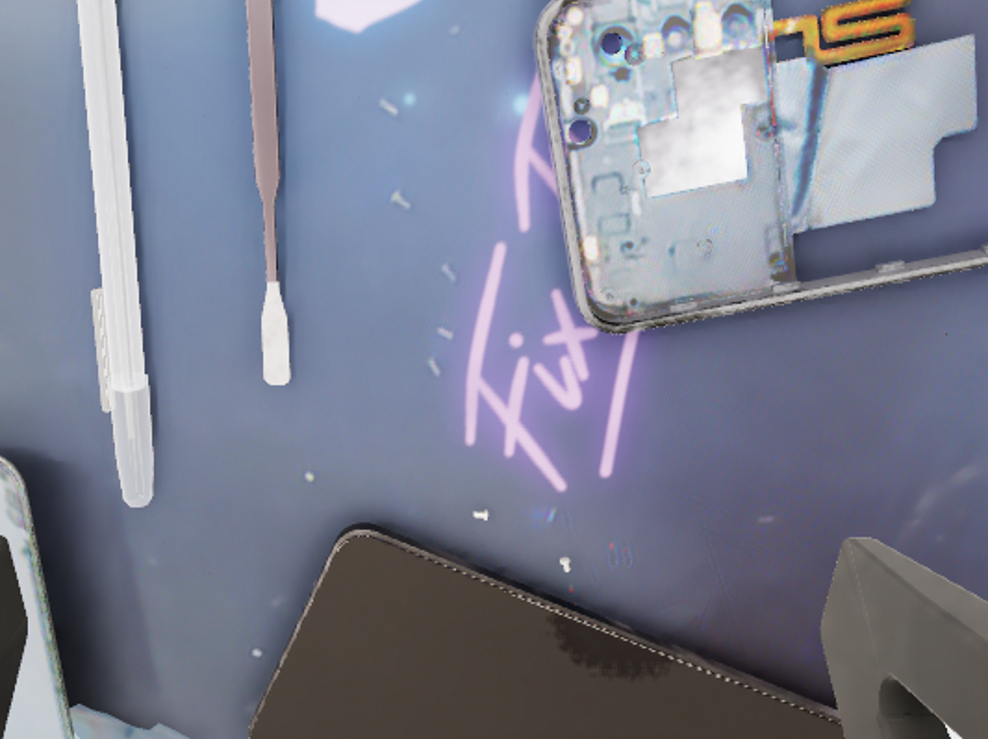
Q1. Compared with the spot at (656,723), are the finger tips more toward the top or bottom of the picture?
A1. top

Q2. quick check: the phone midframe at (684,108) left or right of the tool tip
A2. right

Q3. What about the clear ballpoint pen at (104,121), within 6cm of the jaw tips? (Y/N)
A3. N

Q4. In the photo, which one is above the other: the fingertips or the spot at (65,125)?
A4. the spot at (65,125)

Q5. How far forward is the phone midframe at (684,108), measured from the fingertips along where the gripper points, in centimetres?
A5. 13.8cm

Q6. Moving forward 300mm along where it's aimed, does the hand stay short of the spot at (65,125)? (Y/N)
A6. N

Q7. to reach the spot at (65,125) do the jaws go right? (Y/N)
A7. N

